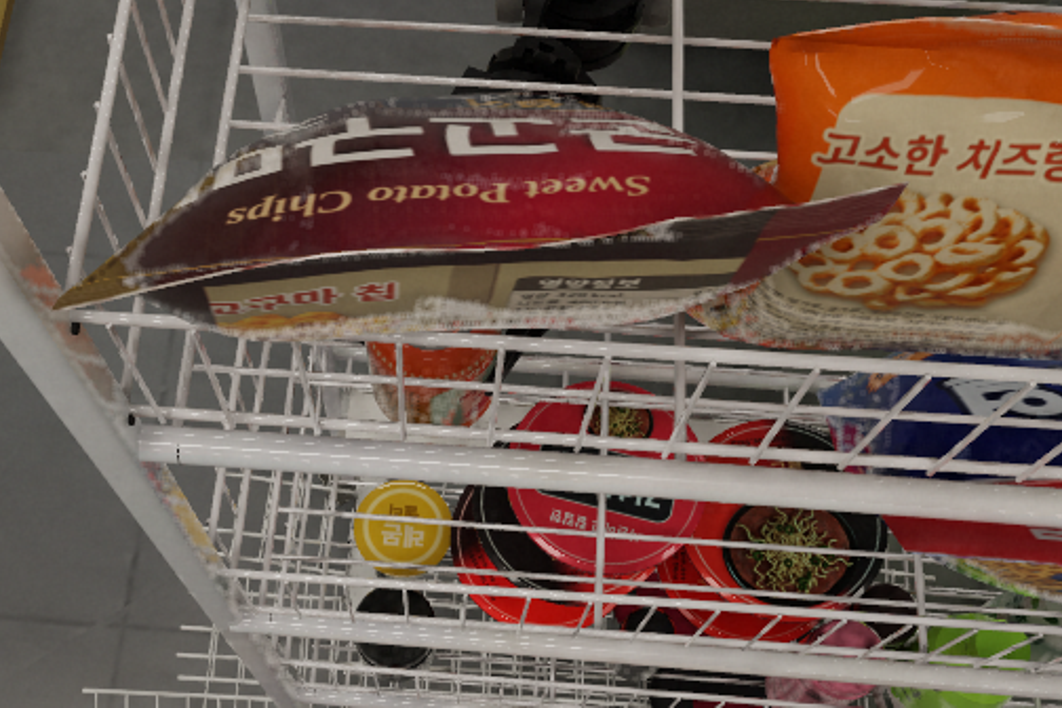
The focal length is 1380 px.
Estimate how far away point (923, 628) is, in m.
0.684
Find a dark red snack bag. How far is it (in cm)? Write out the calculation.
Position in the image: (690, 226)
Opposite edges: (145, 229), (901, 192)
Size in the image = sqrt((901 - 145)**2 + (229 - 192)**2) = 757 px
Real size ~ 15.1 cm
Distance from the camera = focal length * real size / size in the image = 1380 * 15.1 / 757 = 27.5 cm
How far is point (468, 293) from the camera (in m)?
0.295
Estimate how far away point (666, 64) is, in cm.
159.4
